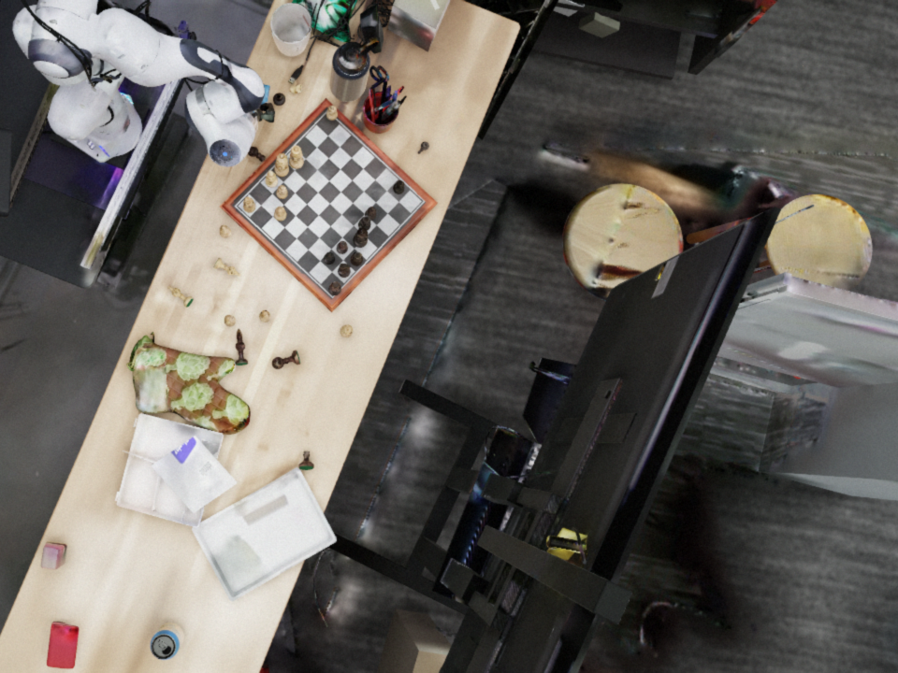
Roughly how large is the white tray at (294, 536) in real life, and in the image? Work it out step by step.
True size ≈ 29.1 cm
Endpoints: (210, 565), (318, 503)
Size in the image = √((318 − 210)² + (565 − 503)²) = 125 px
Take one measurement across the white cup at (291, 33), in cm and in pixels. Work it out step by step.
True size ≈ 12.7 cm
Endpoints: (291, 3), (291, 55)
Size in the image = 55 − 3 = 52 px
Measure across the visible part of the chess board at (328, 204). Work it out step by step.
True size ≈ 37.7 cm
Endpoints: (273, 151), (384, 258)
Size in the image = √((384 − 273)² + (258 − 151)²) = 154 px
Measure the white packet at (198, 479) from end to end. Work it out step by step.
True size ≈ 14.9 cm
Endpoints: (173, 450), (215, 498)
Size in the image = √((215 − 173)² + (498 − 450)²) = 64 px
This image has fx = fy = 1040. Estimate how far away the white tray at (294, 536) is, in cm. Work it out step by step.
Depth = focal length × true size ÷ size in the image = 1040 × 29.1 ÷ 125 = 242.1 cm
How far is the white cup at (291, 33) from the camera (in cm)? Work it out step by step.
Depth = focal length × true size ÷ size in the image = 1040 × 12.7 ÷ 52 = 254.0 cm
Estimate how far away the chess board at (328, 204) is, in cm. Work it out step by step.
Depth = focal length × true size ÷ size in the image = 1040 × 37.7 ÷ 154 = 254.6 cm
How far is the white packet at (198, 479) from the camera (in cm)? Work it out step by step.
Depth = focal length × true size ÷ size in the image = 1040 × 14.9 ÷ 64 = 242.1 cm
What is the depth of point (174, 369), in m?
2.471
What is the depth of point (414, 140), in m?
2.566
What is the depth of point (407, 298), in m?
2.530
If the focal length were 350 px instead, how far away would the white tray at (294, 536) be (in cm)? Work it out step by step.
Depth = focal length × true size ÷ size in the image = 350 × 29.1 ÷ 125 = 81.5 cm
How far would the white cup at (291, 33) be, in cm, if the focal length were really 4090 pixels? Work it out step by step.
Depth = focal length × true size ÷ size in the image = 4090 × 12.7 ÷ 52 = 998.9 cm
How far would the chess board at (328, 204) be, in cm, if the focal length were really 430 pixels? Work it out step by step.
Depth = focal length × true size ÷ size in the image = 430 × 37.7 ÷ 154 = 105.3 cm
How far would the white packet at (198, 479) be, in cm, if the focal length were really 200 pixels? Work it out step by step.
Depth = focal length × true size ÷ size in the image = 200 × 14.9 ÷ 64 = 46.6 cm
